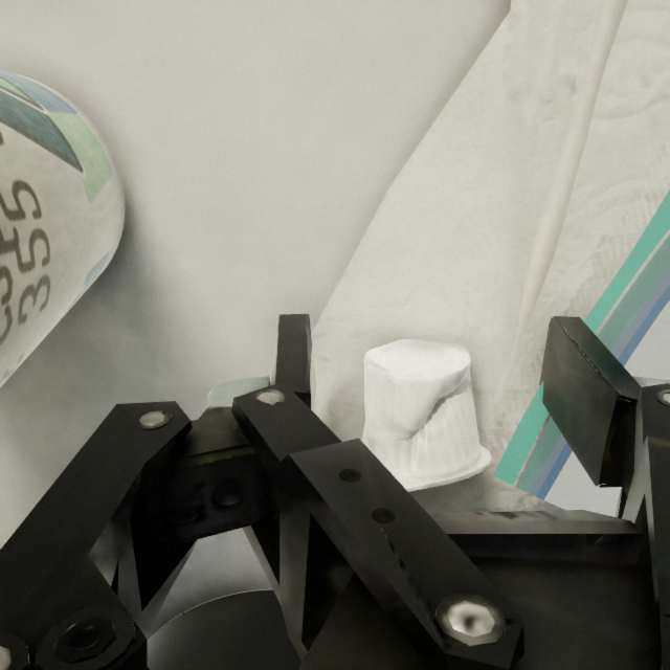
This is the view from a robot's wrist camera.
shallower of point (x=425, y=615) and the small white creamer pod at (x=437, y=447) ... point (x=425, y=615)
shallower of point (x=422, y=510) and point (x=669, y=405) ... point (x=422, y=510)
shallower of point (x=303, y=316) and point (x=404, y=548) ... point (x=404, y=548)
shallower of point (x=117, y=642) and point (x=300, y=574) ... point (x=117, y=642)
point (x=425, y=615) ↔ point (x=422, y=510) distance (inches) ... 0.7
